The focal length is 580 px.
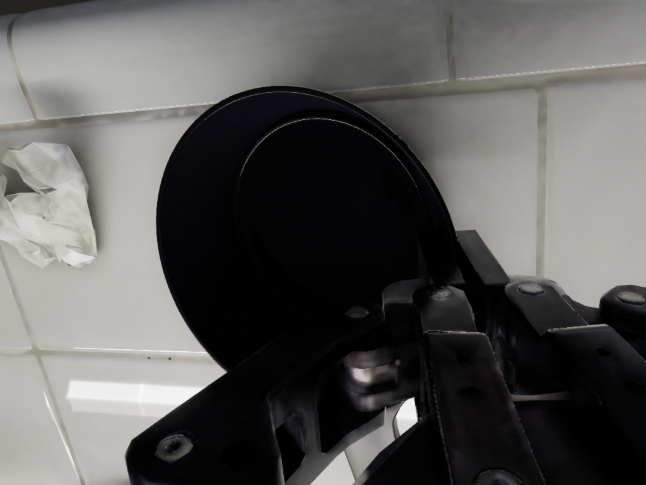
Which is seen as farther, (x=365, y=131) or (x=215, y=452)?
(x=365, y=131)

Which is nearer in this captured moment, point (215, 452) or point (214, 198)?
point (215, 452)

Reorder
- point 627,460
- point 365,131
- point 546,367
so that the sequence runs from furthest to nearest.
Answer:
point 365,131, point 546,367, point 627,460

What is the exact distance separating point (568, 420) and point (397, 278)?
0.343ft

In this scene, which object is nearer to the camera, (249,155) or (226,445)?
(226,445)

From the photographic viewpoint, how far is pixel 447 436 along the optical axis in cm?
7.7

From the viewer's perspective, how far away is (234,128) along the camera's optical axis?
169 millimetres

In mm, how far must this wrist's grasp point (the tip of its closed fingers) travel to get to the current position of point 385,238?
26

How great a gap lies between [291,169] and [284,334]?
0.09m

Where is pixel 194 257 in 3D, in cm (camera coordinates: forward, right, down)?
(18.3, -4.1, 0.5)

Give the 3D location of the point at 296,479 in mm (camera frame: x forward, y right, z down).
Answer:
(105, -5, 43)

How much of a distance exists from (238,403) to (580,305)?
78 millimetres

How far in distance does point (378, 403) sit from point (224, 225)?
96 mm

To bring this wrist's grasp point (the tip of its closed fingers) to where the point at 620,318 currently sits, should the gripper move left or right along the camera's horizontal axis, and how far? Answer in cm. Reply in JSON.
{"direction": "right", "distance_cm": 2.3}

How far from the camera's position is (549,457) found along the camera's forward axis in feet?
0.27

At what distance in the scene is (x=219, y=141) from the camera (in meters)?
0.17

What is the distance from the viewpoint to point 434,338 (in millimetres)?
99

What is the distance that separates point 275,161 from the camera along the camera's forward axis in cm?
18.8

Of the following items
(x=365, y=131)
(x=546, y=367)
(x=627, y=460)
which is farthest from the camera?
(x=365, y=131)

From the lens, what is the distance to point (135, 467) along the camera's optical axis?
0.08 metres

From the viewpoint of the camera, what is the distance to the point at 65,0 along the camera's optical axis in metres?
1.19

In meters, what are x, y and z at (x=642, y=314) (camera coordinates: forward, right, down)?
(0.111, 0.061, 0.014)

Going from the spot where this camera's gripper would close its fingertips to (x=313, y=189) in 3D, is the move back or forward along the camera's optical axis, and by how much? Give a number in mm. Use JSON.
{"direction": "forward", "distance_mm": 19}

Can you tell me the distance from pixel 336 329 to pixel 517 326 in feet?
0.12

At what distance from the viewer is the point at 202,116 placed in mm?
152

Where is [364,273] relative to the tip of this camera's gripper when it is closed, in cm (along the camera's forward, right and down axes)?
(2.6, -2.2, 0.4)

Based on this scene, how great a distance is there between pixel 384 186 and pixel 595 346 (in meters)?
0.10
